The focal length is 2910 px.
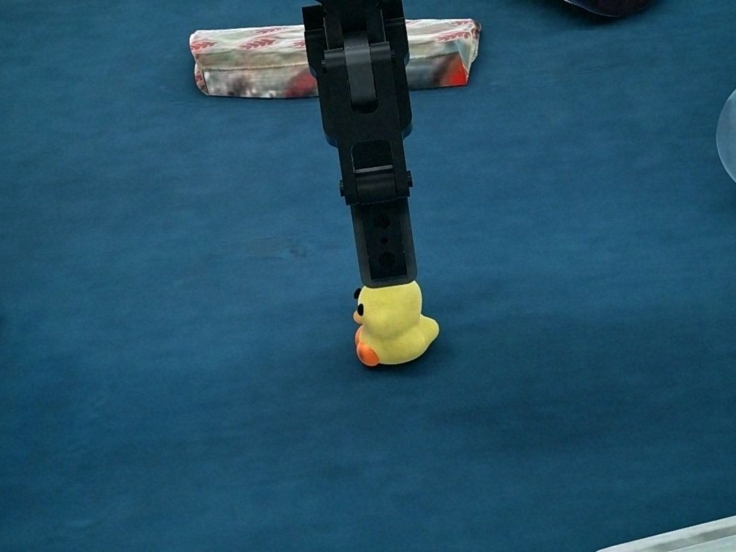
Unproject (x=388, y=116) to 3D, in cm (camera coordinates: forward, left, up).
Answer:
(106.8, -0.8, 5.9)

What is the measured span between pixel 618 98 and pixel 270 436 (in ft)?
1.110

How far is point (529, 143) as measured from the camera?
1.366 m

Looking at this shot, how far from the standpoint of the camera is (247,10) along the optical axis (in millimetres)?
1575

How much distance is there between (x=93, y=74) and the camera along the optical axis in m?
1.518

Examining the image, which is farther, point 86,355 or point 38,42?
point 38,42

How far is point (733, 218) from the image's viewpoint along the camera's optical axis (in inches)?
49.85

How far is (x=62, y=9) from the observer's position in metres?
1.613

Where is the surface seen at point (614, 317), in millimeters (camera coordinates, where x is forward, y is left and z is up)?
(1196, -101, -17)

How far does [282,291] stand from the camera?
49.51 inches

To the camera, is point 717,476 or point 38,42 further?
point 38,42

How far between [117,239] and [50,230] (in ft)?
0.124

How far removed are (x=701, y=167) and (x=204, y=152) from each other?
246 mm

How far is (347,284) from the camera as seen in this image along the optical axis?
125.6cm

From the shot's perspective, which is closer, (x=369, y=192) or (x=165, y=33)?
(x=369, y=192)

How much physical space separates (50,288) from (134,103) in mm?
207

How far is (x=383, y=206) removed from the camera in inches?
43.28

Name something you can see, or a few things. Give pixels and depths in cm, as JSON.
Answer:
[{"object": "yellow toy duck", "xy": [382, 334], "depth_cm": 116.8}, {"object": "beige food package", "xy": [250, 49], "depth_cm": 147.0}]
